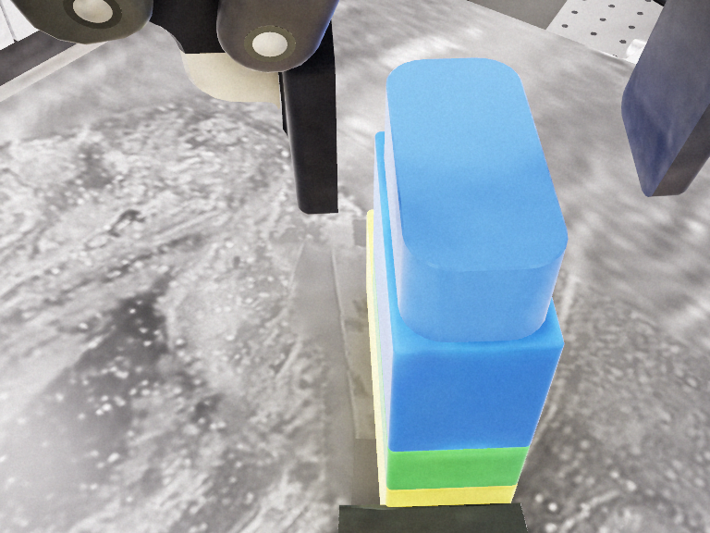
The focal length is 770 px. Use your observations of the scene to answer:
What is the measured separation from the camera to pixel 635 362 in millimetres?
251

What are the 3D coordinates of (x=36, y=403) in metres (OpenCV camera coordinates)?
(-0.101, 0.043, 0.242)

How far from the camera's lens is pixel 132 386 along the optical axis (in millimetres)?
246

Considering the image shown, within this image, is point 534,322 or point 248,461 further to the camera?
point 248,461

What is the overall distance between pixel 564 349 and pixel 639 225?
0.226ft

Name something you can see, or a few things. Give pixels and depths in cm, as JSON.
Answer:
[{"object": "blue brick", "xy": [443, 289], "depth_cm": 12.9}]

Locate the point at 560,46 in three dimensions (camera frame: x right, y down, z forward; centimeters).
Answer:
(9.9, -10.6, 37.1)

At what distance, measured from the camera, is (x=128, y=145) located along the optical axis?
32.5 centimetres

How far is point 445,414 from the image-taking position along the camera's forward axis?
15.6 cm

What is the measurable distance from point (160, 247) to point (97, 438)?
79 mm

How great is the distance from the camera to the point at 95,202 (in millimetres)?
302

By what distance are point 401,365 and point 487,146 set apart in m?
0.04

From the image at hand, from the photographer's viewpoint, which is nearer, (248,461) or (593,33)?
(248,461)

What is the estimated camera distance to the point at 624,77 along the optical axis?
0.35 metres

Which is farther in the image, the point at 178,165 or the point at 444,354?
the point at 178,165

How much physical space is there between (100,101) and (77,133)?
0.02 metres

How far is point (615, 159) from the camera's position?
0.32 metres

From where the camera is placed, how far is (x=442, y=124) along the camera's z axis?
0.15 meters
